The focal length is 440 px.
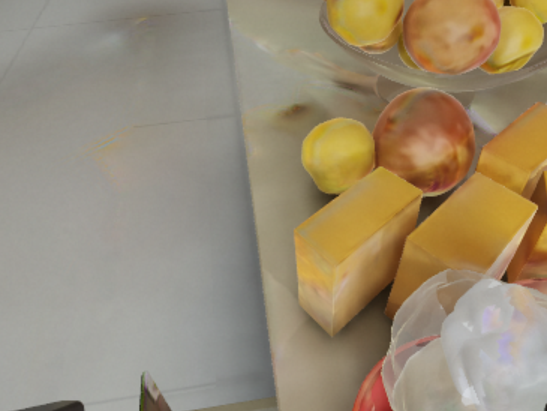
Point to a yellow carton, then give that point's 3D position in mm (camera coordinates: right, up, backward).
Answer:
(357, 227), at (56, -14, -293)

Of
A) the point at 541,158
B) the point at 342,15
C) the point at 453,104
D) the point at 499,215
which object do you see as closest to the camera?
the point at 499,215

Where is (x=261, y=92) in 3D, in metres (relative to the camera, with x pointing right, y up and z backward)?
(-0.015, 0.150, -0.585)

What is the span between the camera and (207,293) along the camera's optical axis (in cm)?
90.9

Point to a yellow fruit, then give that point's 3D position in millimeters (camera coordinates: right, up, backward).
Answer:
[330,150], at (50, 48, -382)

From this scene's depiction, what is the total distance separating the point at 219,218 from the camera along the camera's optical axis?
41.31 inches

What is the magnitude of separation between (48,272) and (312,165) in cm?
79.3

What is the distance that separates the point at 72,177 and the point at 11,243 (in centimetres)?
23.0

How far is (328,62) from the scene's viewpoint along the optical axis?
0.63 meters

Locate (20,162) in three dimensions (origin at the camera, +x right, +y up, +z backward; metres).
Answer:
(-0.696, 0.119, -1.238)

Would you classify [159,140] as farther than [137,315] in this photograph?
Yes

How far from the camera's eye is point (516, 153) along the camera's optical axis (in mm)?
329

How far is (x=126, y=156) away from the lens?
4.032ft

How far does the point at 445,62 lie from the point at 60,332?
0.82 meters

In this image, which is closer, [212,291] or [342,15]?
[342,15]

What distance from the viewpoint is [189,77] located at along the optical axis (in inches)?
59.35

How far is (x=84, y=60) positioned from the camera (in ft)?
5.35

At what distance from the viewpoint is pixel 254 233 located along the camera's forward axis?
101.1 centimetres

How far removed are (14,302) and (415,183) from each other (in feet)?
2.86

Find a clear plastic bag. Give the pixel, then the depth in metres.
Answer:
(501, 360), 0.194 metres
